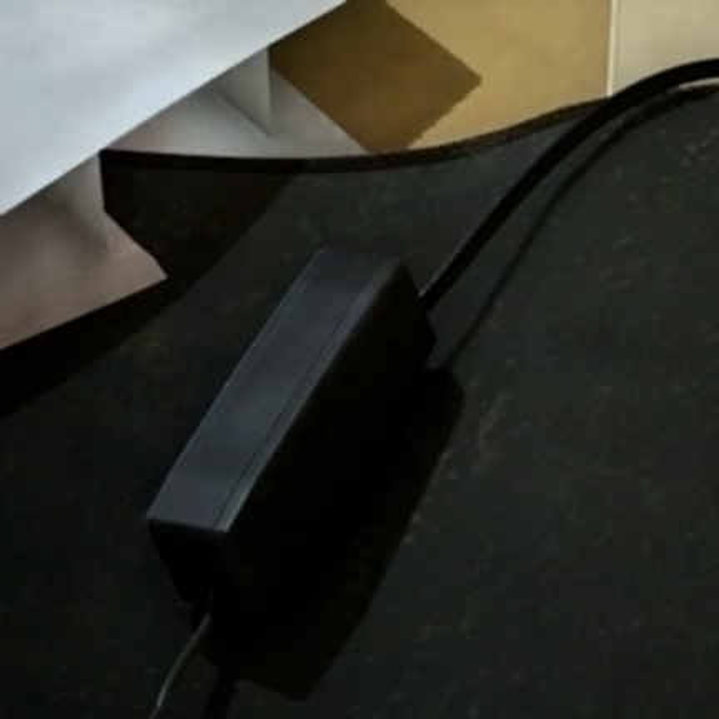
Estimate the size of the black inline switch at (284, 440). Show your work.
True size ≈ 5.8 cm
Edge pixels: (185, 600), (399, 259)
Size in pixels = sqrt((399 - 185)^2 + (600 - 259)^2) = 403 px
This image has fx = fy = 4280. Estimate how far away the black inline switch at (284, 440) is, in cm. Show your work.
Depth = focal length * true size / size in pixels = 4280 * 5.8 / 403 = 61.6 cm
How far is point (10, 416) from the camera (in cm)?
62.9
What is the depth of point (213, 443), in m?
0.596
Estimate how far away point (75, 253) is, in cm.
65.0
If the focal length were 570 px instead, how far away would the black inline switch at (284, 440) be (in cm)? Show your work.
Depth = focal length * true size / size in pixels = 570 * 5.8 / 403 = 8.2 cm
